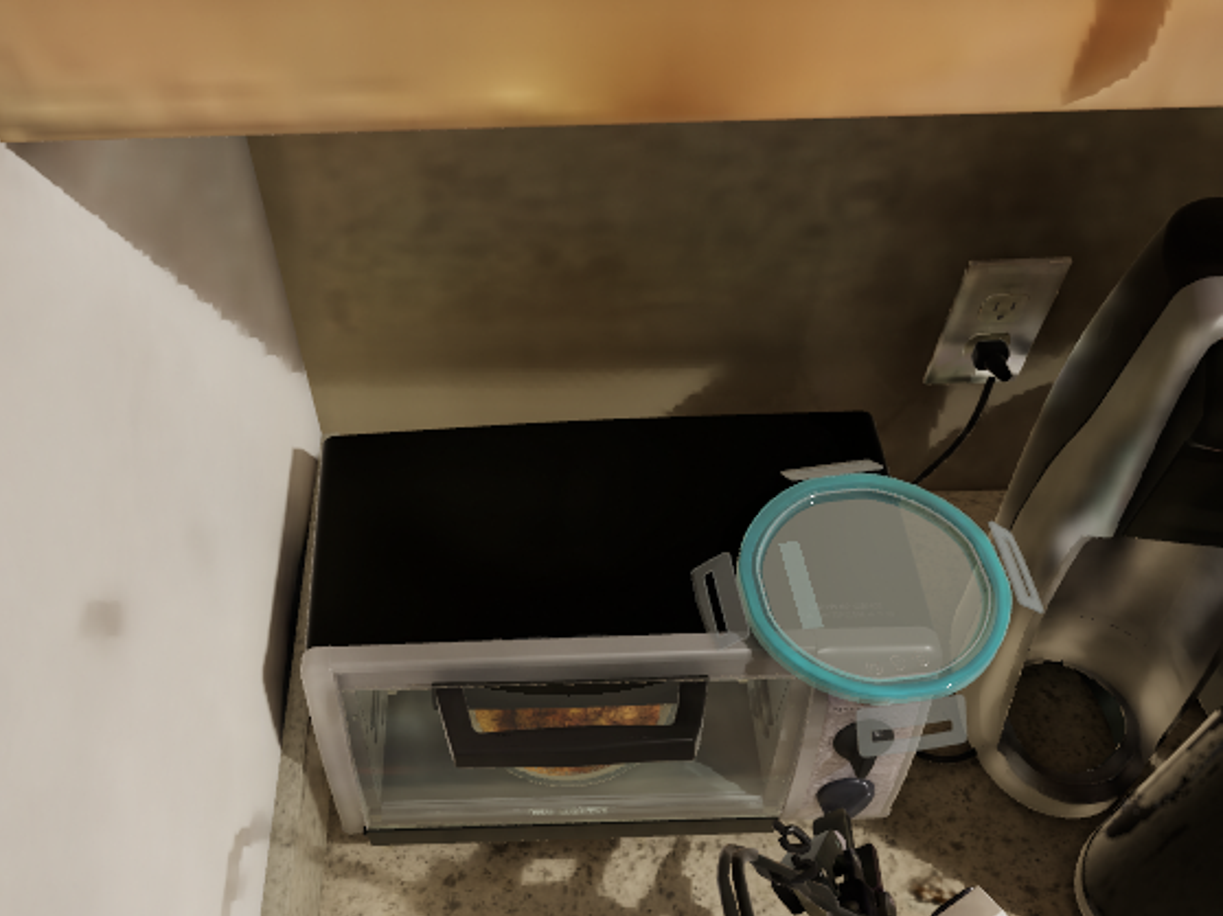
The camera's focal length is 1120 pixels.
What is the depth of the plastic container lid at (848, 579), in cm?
66.5
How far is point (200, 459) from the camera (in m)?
0.604
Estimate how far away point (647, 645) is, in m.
0.685
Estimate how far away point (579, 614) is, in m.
0.702
